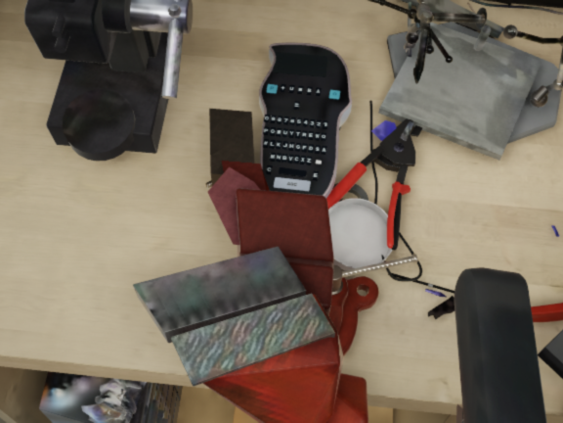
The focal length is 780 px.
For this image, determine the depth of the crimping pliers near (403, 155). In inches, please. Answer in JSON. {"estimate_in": 34.6}
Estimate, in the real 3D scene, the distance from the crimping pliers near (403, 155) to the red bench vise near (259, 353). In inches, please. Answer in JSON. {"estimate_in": 13.8}
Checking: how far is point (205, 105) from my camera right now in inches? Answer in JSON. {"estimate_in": 36.7}
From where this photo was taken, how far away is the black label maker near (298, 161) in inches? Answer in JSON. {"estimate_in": 33.1}
